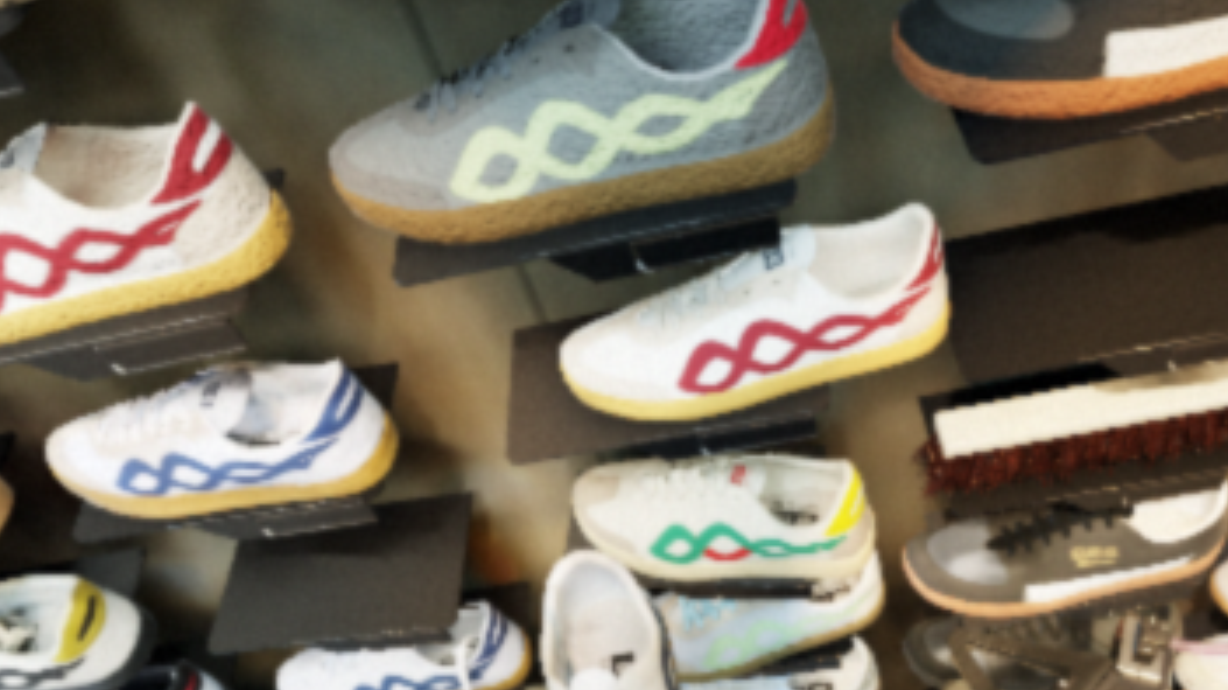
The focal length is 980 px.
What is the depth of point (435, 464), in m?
0.83
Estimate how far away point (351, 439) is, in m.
0.63
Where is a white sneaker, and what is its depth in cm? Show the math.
Location: (778, 334)
Edge pixels: (563, 374), (944, 267)
Size in pixels = sqrt((944 - 563)^2 + (374 - 267)^2) = 396 px
Real size: about 24.5 cm
Depth = focal length * real size / size in pixels = 980 * 24.5 / 396 = 60.6 cm
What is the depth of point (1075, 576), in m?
0.83
